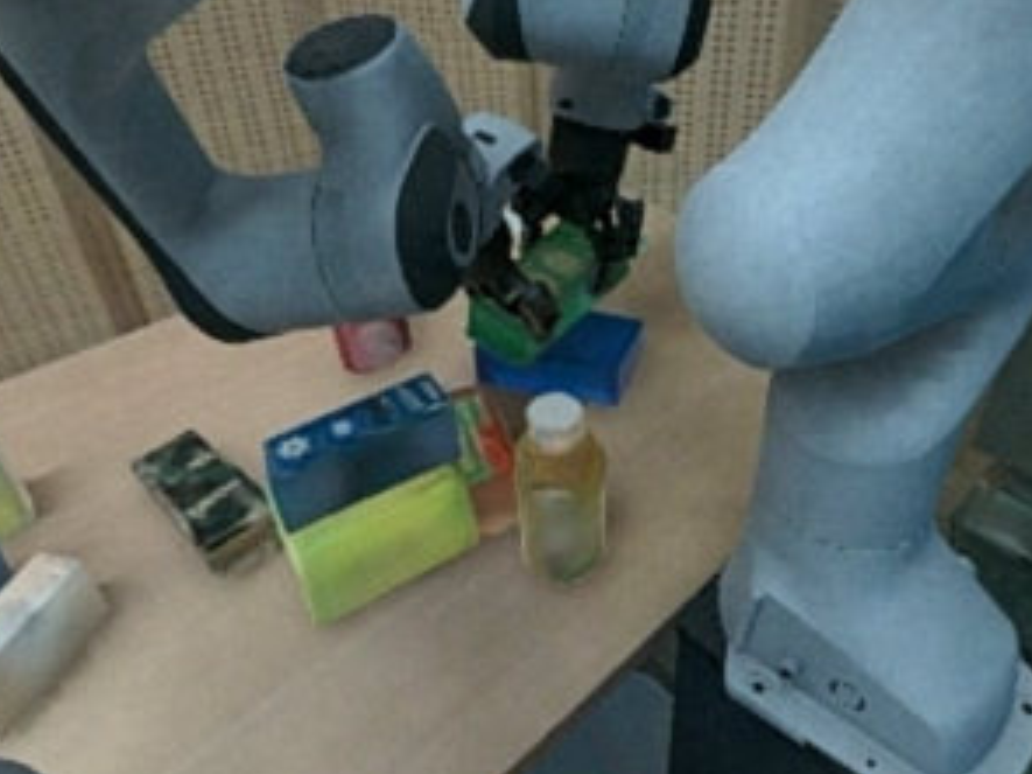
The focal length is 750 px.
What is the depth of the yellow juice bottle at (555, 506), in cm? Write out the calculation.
Real size ≈ 6.5 cm
Edge pixels: (518, 506), (604, 506)
Size in the image = 604 - 518 = 86 px
Distance from the camera = focal length · real size / size in the image = 750 · 6.5 / 86 = 56.7 cm
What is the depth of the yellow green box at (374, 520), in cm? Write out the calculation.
Real size ≈ 13.1 cm
Edge pixels: (290, 553), (464, 485)
Size in the image = √((464 - 290)² + (553 - 485)²) = 187 px
Distance from the camera = focal length · real size / size in the image = 750 · 13.1 / 187 = 52.5 cm
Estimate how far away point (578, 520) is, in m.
0.559
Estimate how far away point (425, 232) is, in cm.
40.7
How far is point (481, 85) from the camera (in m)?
1.417
